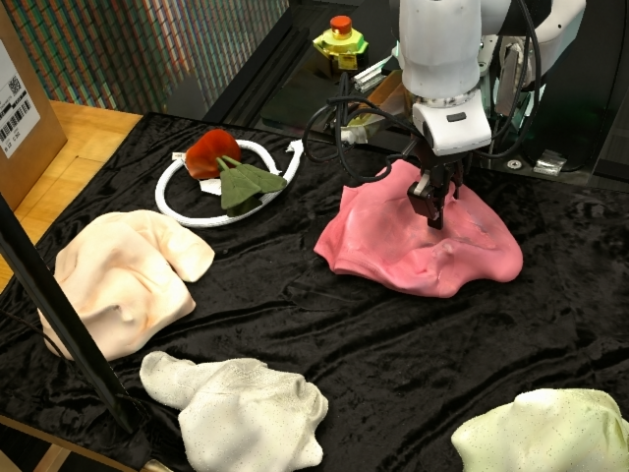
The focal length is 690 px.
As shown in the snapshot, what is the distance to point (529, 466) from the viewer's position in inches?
25.06

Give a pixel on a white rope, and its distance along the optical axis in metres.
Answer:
(163, 178), 1.120 metres

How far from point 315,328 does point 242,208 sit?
0.245 m

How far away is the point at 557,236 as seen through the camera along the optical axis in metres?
0.951

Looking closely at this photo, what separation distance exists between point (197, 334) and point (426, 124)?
397 millimetres

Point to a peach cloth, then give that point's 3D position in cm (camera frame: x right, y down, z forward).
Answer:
(117, 265), at (-26.3, 4.0, 92.0)

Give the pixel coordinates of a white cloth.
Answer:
(276, 428)

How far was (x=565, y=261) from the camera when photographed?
922mm

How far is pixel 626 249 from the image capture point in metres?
0.922

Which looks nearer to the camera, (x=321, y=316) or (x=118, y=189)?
(x=321, y=316)

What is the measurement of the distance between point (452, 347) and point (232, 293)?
1.009 ft

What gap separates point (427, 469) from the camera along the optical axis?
75.1 centimetres

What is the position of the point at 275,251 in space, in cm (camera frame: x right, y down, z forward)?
(-5.6, 2.2, 99.9)

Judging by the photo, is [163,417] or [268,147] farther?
[268,147]

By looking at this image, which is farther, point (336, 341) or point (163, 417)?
point (336, 341)

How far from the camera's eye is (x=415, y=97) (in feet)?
2.556

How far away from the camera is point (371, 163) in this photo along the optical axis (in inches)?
43.34

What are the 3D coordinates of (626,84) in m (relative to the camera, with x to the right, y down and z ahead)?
(0.562, -0.273, 1.244)

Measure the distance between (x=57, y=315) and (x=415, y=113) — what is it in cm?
43.9

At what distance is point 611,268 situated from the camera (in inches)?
35.64
